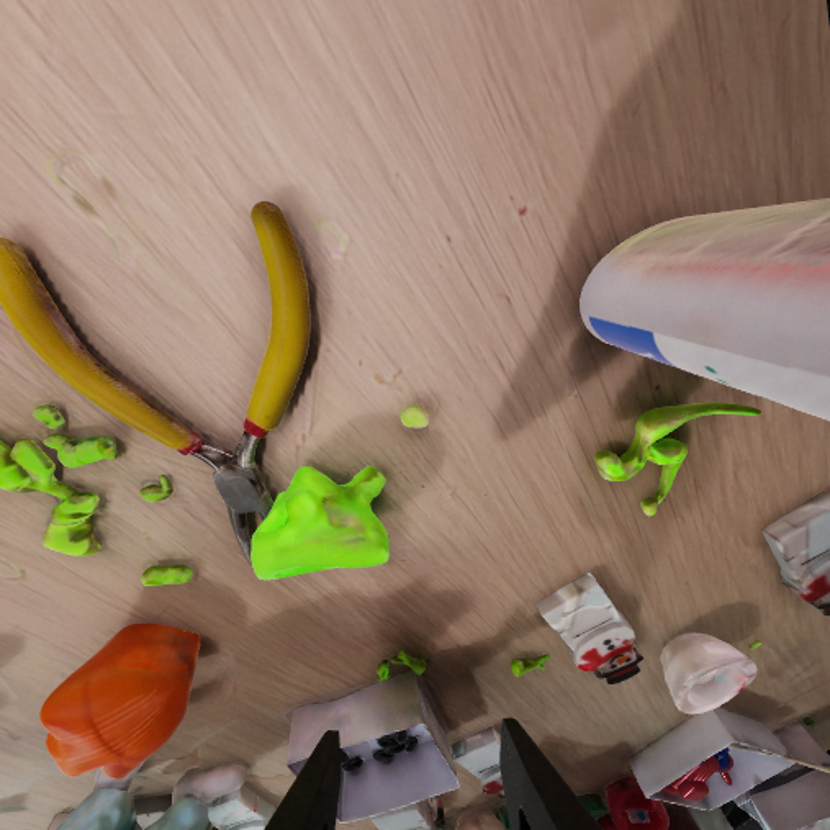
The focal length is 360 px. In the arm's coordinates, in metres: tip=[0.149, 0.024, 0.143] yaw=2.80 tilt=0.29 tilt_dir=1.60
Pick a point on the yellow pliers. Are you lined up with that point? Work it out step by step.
Yellow pliers: pixel (28, 288)
Going straight down, the gripper lands at: (395, 535)
Gap right in the picture ≈ -0.095 m
Gap up in the picture ≈ 0.098 m
Picture right, in the arm's axes = (cos(yaw), sin(yaw)) = (cos(2.80), sin(2.80)) = (-0.942, 0.335)
Picture up, in the arm's axes = (-sin(yaw), cos(yaw)) = (-0.335, -0.942)
Move = gap right * picture right + gap up * picture up = -0.095 * (-0.942, 0.335) + 0.098 * (-0.335, -0.942) = (0.057, -0.124) m
Target = tip + move = (0.149, 0.024) + (0.057, -0.124) = (0.206, -0.100) m
Distance to move = sqrt(0.057^2 + (-0.124)^2) = 0.136 m
Lined up (within 0.02 m)? 0.136 >= 0.02, so no
